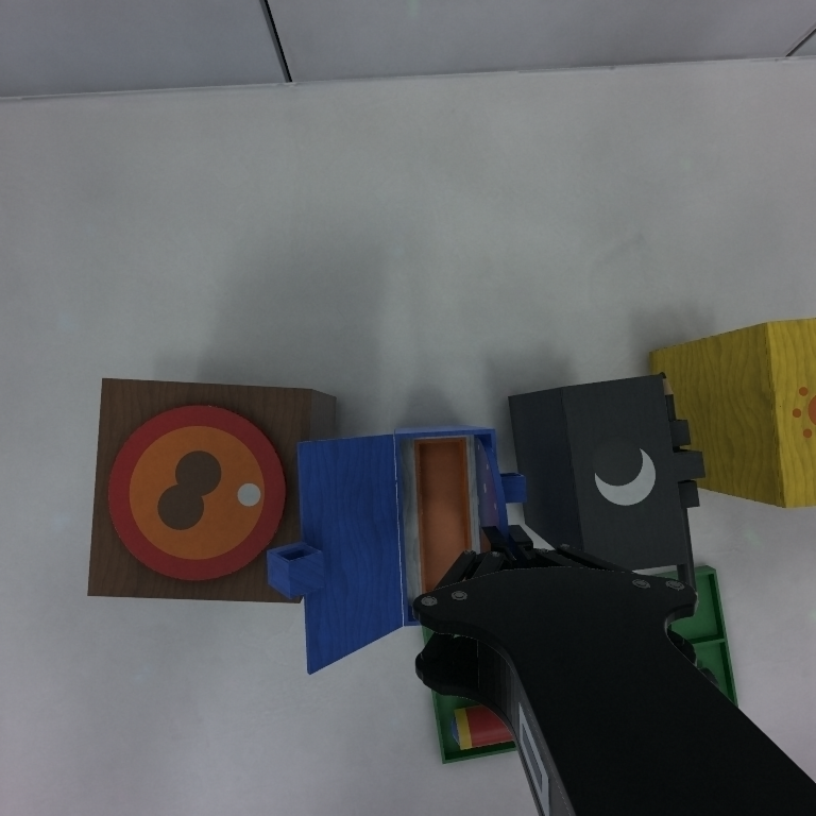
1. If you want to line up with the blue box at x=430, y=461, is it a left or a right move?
left
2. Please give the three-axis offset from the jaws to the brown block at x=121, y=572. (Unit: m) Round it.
left by 0.20, down by 0.02, forward by 0.02
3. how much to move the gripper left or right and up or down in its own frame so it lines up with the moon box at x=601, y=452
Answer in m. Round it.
right by 0.06, up by 0.04
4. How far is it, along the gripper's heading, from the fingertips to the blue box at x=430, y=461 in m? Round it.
0.04
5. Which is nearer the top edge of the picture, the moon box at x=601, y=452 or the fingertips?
the moon box at x=601, y=452
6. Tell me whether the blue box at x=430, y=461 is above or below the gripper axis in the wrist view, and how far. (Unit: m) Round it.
up by 0.03
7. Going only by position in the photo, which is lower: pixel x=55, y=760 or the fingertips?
pixel x=55, y=760
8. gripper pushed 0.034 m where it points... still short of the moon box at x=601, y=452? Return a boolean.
false
